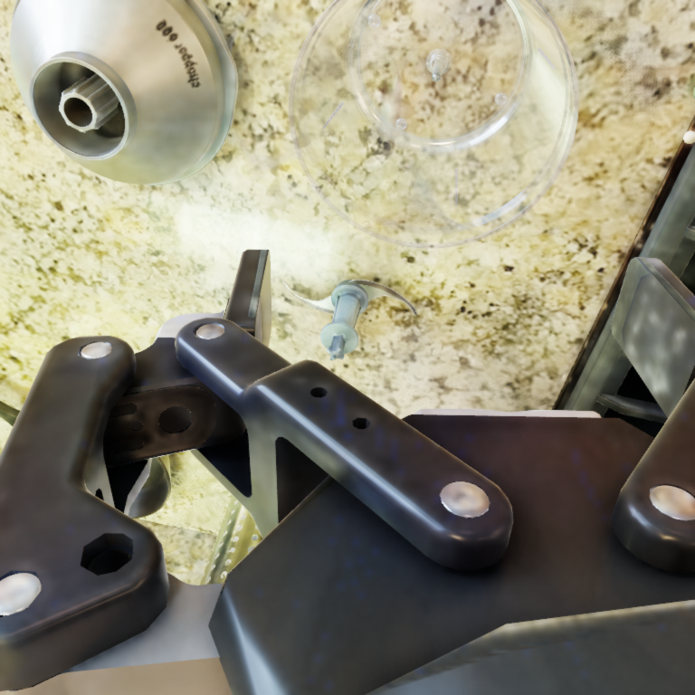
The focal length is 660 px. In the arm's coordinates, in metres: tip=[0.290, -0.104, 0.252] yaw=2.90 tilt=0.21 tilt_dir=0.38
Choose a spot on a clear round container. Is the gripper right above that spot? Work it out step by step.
Clear round container: pixel (399, 144)
Where the gripper would land: (462, 21)
Gap right in the picture ≈ -0.028 m
Gap up in the picture ≈ -0.073 m
Picture right, in the arm's axes = (cos(yaw), sin(yaw)) = (cos(2.90), sin(2.90)) = (-0.971, 0.239)
Picture up, in the arm's axes = (-sin(yaw), cos(yaw)) = (-0.239, -0.971)
Move = gap right * picture right + gap up * picture up = -0.028 * (-0.971, 0.239) + (-0.073) * (-0.239, -0.971) = (0.045, 0.064) m
Target = tip + move = (0.290, -0.104) + (0.045, 0.064) = (0.335, -0.040) m
Length of the move = sqrt(0.045^2 + 0.064^2) = 0.078 m
Lined up (within 0.02 m)? 0.078 >= 0.02, so no
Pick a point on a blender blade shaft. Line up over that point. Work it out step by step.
Blender blade shaft: pixel (347, 339)
Where the gripper would land: (462, 21)
Gap right in the picture ≈ -0.048 m
Gap up in the picture ≈ -0.197 m
Picture right, in the arm's axes = (cos(yaw), sin(yaw)) = (cos(2.90), sin(2.90)) = (-0.971, 0.239)
Picture up, in the arm's axes = (-sin(yaw), cos(yaw)) = (-0.239, -0.971)
Move = gap right * picture right + gap up * picture up = -0.048 * (-0.971, 0.239) + (-0.197) * (-0.239, -0.971) = (0.094, 0.180) m
Target = tip + move = (0.290, -0.104) + (0.094, 0.180) = (0.384, 0.076) m
Length of the move = sqrt(0.094^2 + 0.180^2) = 0.203 m
Lined up to begin with (within 0.02 m)? 0.203 >= 0.02, so no
